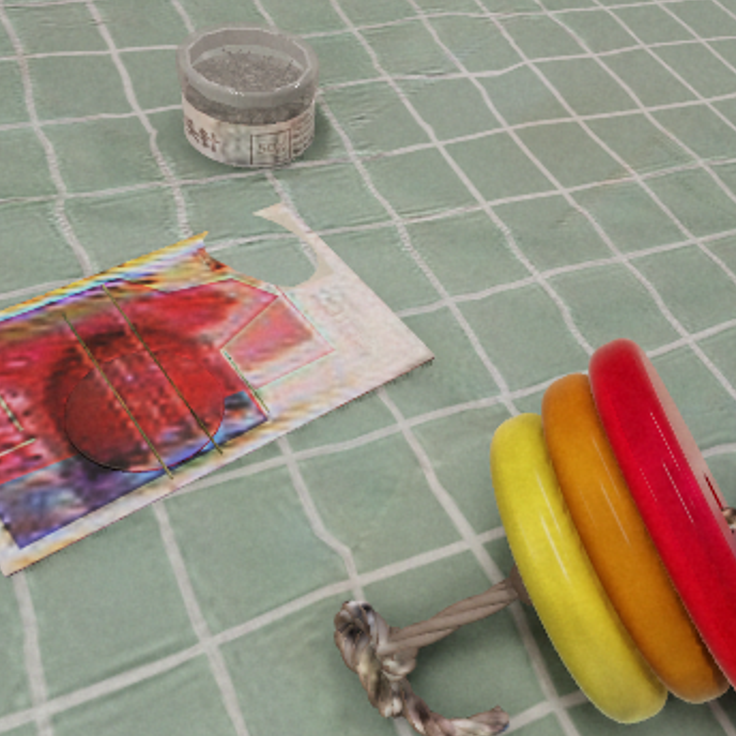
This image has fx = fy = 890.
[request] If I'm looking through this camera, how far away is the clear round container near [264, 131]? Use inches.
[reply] I'd say 13.7 inches.
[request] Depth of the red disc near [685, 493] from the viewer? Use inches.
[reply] I'd estimate 6.9 inches.
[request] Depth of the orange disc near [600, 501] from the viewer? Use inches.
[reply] About 7.3 inches from the camera.
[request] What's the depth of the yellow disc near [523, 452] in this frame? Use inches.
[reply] Close to 7.8 inches.
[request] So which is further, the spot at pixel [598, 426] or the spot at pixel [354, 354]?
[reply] The spot at pixel [354, 354] is the more distant one.
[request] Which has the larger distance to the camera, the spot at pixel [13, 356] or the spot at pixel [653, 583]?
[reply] Looks like the spot at pixel [13, 356].
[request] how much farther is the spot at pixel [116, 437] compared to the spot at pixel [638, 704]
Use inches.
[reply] It's 3.2 inches farther away.
